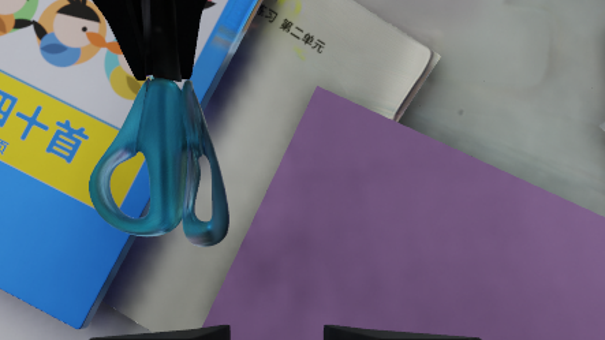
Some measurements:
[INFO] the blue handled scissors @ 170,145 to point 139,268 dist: 103 mm
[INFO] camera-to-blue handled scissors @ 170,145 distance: 237 mm
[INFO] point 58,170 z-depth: 304 mm
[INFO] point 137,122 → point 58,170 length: 88 mm
